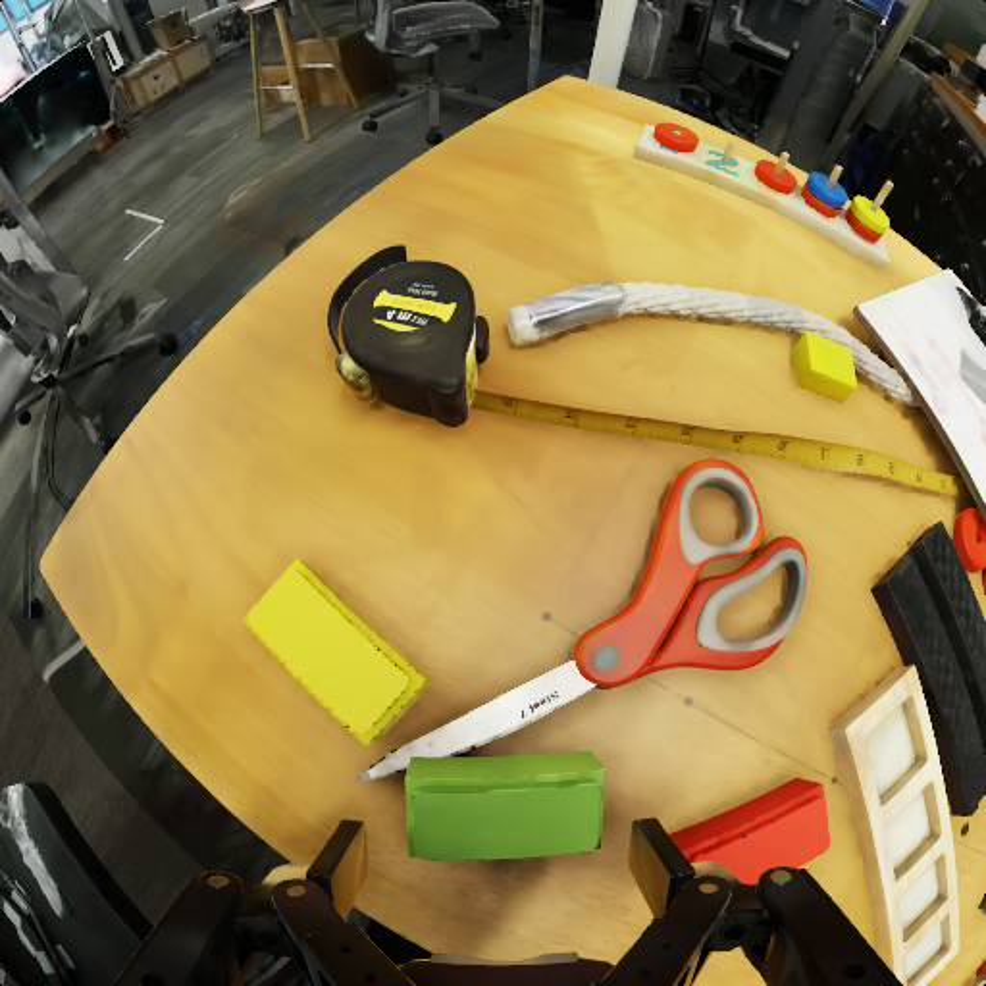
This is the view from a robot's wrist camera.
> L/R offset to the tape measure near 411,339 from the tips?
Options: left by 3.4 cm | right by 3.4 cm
left by 3.4 cm
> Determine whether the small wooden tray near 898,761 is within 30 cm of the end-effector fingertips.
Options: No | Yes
Yes
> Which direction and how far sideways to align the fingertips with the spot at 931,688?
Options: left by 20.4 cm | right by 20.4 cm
right by 20.4 cm
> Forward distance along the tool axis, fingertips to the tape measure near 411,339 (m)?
0.018 m
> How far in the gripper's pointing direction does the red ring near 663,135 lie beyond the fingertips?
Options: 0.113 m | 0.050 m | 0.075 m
0.075 m
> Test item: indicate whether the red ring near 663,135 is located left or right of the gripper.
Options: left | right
right
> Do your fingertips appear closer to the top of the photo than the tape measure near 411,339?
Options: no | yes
no
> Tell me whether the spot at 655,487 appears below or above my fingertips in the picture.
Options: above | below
above
